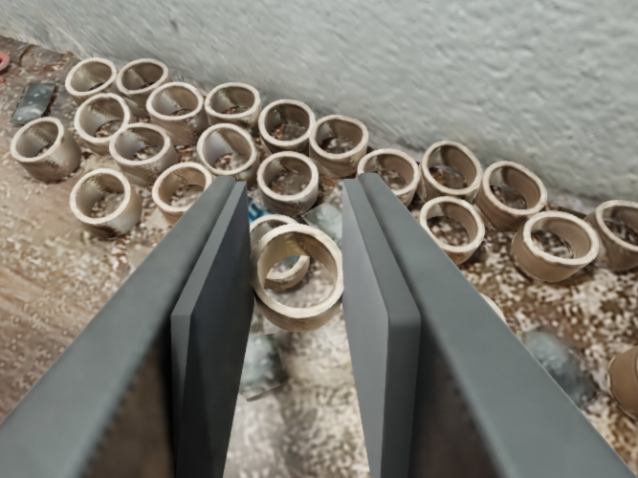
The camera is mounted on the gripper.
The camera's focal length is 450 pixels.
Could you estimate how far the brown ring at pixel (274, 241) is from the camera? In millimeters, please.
About 96 millimetres.

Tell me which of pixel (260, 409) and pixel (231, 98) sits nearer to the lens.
Pixel (260, 409), by the look of it.

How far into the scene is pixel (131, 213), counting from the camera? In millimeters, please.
Its depth is about 148 millimetres.

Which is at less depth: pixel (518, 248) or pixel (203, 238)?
Pixel (203, 238) is in front.

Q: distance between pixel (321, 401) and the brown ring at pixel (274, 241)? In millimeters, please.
Around 59 millimetres, point to point.

